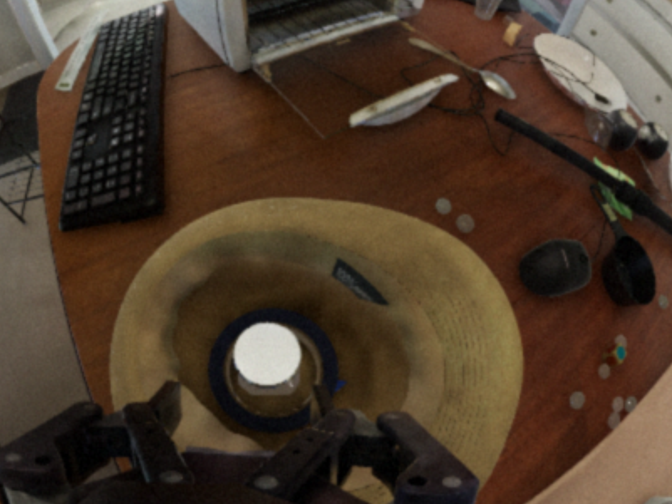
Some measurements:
Taking the blue tape roll at (x=329, y=370) as the reference, the black measuring cup at (x=635, y=283) is farther away by 3.7 inches.
The distance from the camera to the black keyboard at (x=116, y=119) is 15.7 inches.
The z-distance from the camera to the point at (x=151, y=74) is 17.1 inches.
Measured point to point, the black measuring cup at (x=635, y=283) and the blue tape roll at (x=329, y=370) are 16.8 inches apart.
From the lens, the black computer mouse at (x=548, y=278) is about 14.6 inches away.
The depth of the point at (x=121, y=360) is 9.4 inches.
The difference in camera distance, the point at (x=567, y=494) minus the point at (x=441, y=375), is 2.4 inches.
